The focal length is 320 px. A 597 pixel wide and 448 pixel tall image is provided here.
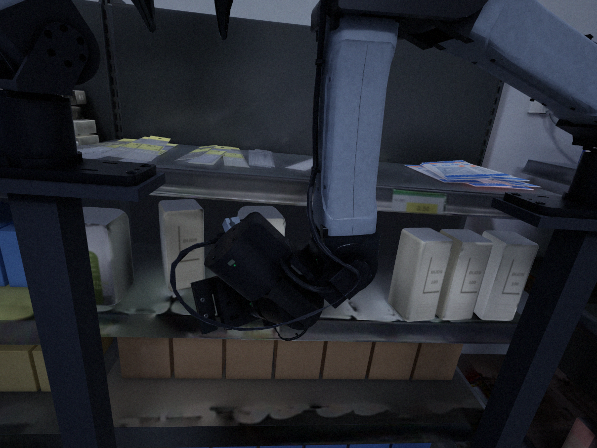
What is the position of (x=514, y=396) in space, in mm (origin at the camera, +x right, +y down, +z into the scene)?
(315, 252, 463)

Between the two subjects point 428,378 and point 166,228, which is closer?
point 166,228

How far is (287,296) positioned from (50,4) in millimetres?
324

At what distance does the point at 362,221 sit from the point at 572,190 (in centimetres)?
28.6

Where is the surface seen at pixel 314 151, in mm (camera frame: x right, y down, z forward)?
(15, -68, 304)

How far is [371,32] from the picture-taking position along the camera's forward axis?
248mm

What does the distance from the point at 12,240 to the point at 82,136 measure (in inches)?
9.50

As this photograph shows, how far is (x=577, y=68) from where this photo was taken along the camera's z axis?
294 mm

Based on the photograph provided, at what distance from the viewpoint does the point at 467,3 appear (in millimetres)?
240

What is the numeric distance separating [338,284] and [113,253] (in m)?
0.415

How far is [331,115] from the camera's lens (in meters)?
0.276

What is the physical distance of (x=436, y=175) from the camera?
645mm

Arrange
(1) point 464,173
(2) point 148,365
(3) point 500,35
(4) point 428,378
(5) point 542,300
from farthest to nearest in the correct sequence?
1. (4) point 428,378
2. (2) point 148,365
3. (1) point 464,173
4. (5) point 542,300
5. (3) point 500,35

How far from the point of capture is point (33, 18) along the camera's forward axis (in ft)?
0.875

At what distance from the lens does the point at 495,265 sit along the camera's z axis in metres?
0.597

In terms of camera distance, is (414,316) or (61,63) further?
(414,316)

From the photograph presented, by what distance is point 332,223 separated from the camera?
29.9 centimetres
